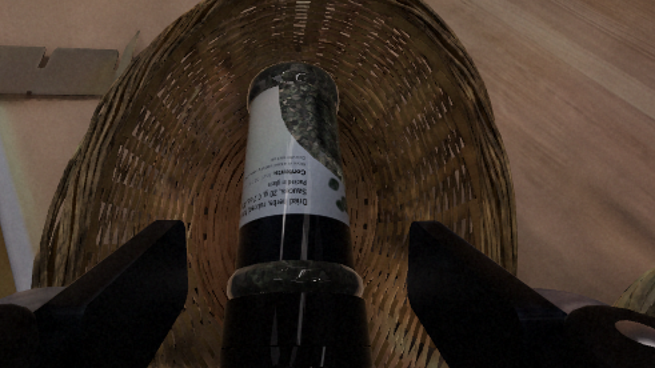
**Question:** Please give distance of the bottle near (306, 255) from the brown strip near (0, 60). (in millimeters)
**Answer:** 246 millimeters

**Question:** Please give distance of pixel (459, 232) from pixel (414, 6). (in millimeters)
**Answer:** 105 millimeters

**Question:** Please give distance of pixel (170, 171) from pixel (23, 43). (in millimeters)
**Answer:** 184 millimeters

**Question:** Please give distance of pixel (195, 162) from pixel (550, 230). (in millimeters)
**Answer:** 192 millimeters

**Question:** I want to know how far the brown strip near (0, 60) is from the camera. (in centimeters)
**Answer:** 17.4 centimeters

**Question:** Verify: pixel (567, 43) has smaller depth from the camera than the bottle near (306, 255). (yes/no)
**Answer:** no

